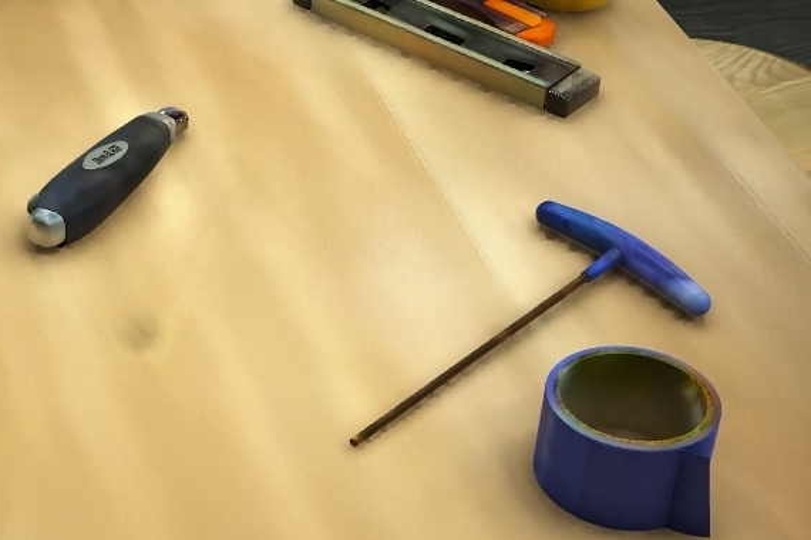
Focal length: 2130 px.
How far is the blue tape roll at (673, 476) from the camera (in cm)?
102.9
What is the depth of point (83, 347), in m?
1.148
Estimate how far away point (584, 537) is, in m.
1.044
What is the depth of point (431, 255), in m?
1.234
